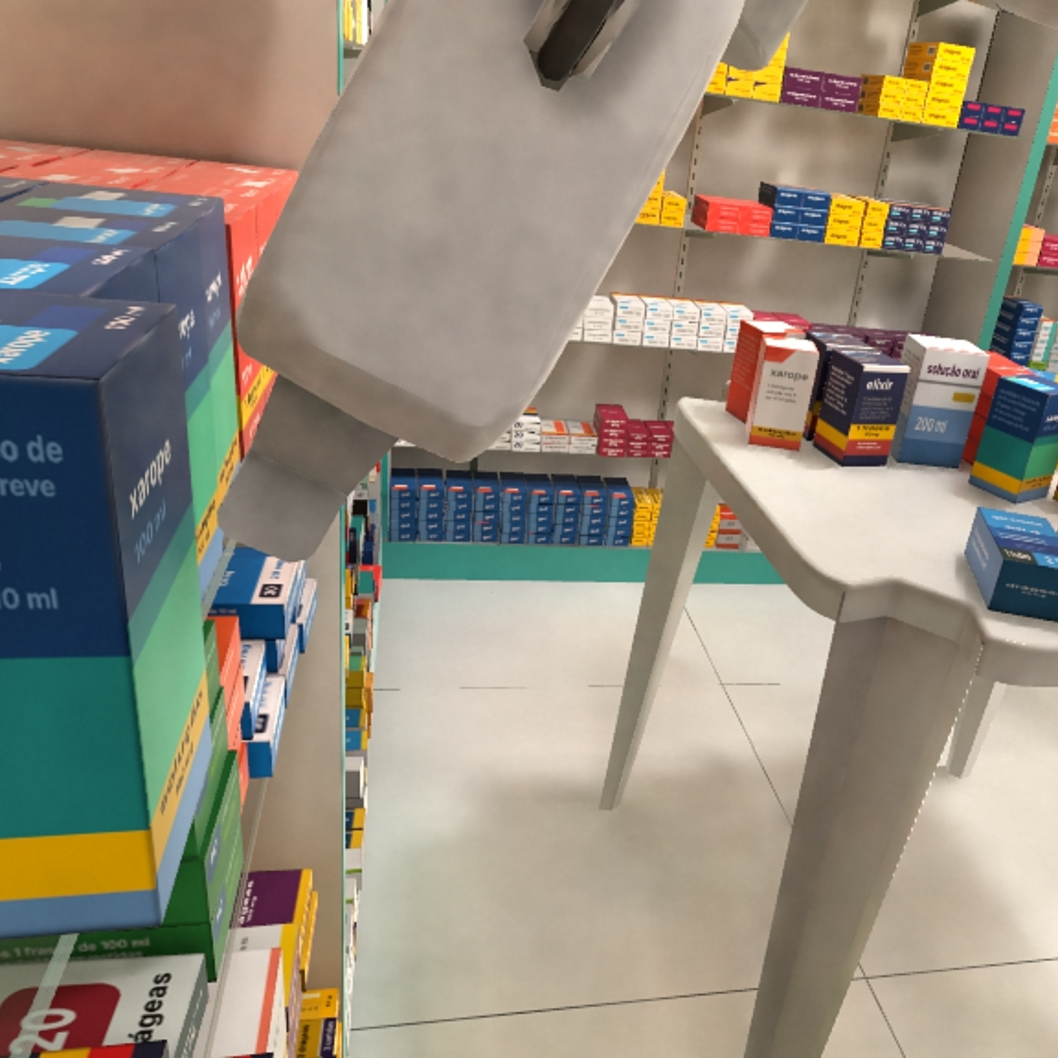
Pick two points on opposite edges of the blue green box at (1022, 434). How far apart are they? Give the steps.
Physical span ≈ 13.7 cm
Endpoints: (1002, 499), (1041, 378)
Apparent span = √((1041 − 1002)² + (499 − 378)²) = 127 px
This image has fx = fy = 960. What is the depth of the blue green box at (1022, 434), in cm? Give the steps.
Distance from the camera = focal length × physical span / apparent span = 960 × 13.7 / 127 = 103.6 cm
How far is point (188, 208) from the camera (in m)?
0.35
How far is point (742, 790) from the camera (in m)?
1.71
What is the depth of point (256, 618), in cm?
55.7
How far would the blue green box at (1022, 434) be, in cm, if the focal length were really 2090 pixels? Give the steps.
Distance from the camera = focal length × physical span / apparent span = 2090 × 13.7 / 127 = 225.5 cm
